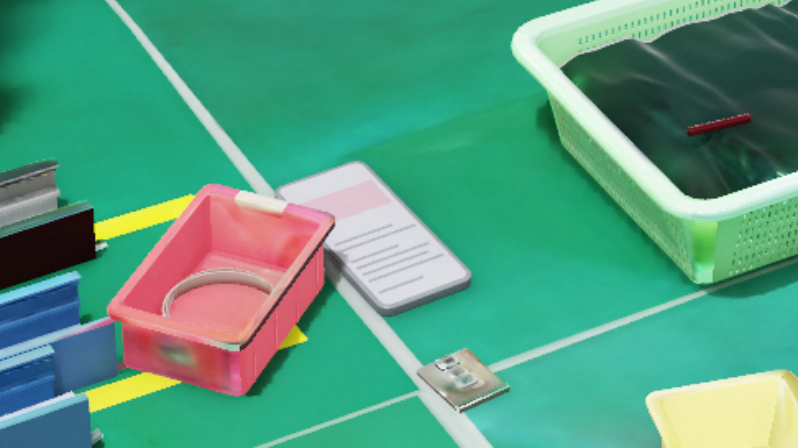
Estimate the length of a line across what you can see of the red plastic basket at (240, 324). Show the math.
Real span ≈ 10.4 cm
Edge pixels: (159, 239), (288, 332)
Apparent span = √((288 - 159)² + (332 - 239)²) = 159 px
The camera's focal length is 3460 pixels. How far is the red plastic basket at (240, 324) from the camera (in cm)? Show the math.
Distance = focal length · real span / apparent span = 3460 · 10.4 / 159 = 226.3 cm
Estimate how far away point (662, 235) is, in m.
2.343
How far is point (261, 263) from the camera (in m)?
2.322
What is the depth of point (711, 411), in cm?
216.2
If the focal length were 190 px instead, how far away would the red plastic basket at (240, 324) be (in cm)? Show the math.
Distance = focal length · real span / apparent span = 190 · 10.4 / 159 = 12.4 cm
